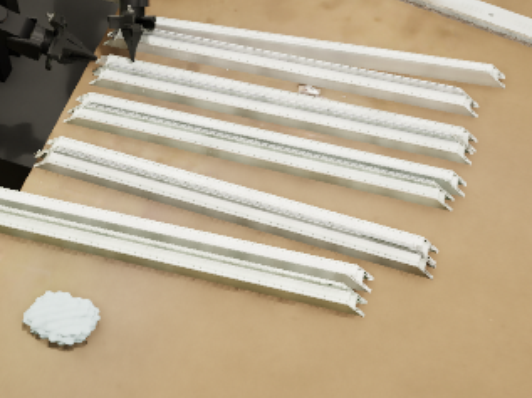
The width of the white cloth is 0.13 m.
The image puts the white cloth at a depth of 2.14 m.
